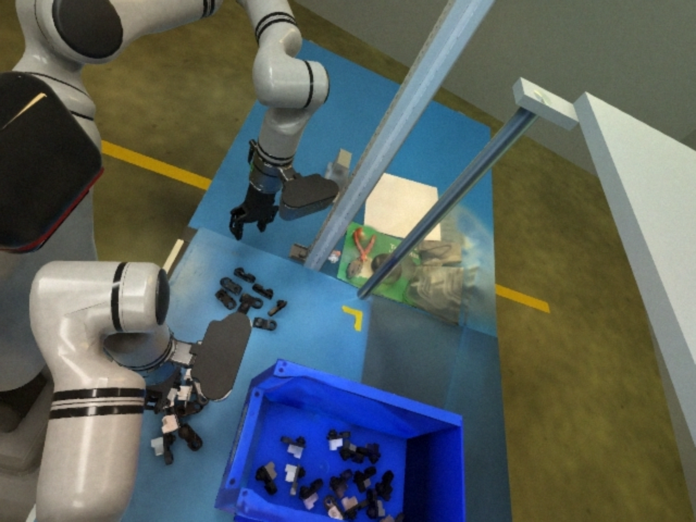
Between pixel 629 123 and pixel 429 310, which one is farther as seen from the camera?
pixel 429 310

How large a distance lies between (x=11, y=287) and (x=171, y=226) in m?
1.48

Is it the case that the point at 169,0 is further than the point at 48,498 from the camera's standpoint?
Yes

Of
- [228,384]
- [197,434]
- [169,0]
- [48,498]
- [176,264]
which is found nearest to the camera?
[48,498]

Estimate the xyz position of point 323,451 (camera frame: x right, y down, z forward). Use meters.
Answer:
(-0.044, 0.344, 0.720)

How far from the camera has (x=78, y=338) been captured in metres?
0.29

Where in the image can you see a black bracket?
(164, 440)

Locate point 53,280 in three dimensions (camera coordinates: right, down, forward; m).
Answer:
(-0.213, 0.014, 0.289)

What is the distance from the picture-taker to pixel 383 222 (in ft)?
3.56

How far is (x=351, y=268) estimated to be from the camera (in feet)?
3.12

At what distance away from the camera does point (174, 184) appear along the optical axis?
188.3cm

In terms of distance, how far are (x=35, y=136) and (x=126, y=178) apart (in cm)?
172.2

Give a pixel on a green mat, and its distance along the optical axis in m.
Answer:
(363, 237), 1.028 m

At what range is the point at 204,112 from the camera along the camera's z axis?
2196 mm

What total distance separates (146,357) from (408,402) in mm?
410

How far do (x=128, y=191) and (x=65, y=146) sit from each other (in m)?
1.66

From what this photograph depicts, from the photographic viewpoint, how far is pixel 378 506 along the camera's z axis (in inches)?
27.38

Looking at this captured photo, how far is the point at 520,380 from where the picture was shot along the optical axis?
2.07m

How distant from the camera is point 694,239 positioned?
1.346 feet
